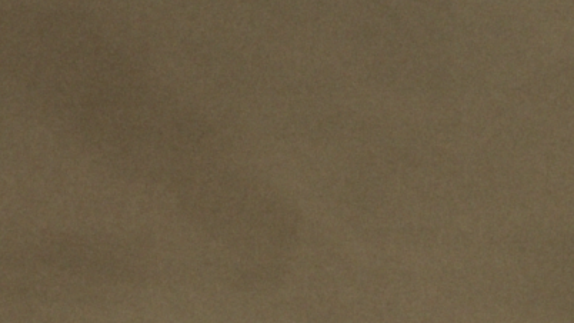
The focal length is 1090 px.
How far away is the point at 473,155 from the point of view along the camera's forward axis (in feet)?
0.431

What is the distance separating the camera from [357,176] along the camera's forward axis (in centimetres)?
13.5

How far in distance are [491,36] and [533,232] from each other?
0.029 metres

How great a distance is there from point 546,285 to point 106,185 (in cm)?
5.8

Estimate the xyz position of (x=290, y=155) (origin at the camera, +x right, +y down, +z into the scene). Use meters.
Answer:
(0.000, -0.001, 0.134)

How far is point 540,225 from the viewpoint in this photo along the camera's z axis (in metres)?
0.136

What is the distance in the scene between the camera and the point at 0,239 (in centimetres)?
14.8

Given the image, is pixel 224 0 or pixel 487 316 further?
pixel 487 316

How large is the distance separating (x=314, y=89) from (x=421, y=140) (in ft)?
0.047

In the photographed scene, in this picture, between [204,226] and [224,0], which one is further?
[204,226]

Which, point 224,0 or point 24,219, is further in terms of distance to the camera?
point 24,219

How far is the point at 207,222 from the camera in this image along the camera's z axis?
14.2 cm

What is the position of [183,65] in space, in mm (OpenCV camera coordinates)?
(-12, -11, 128)

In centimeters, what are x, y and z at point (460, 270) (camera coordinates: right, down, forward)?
(2.2, 1.4, 14.2)

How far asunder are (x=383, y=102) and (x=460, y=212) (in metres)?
0.019

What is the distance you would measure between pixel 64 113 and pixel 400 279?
0.160 feet

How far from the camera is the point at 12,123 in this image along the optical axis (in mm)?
136

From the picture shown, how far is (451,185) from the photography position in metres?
0.134

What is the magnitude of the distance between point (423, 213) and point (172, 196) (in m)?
0.032

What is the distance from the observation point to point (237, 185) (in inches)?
5.42

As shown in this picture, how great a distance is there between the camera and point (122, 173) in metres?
0.139
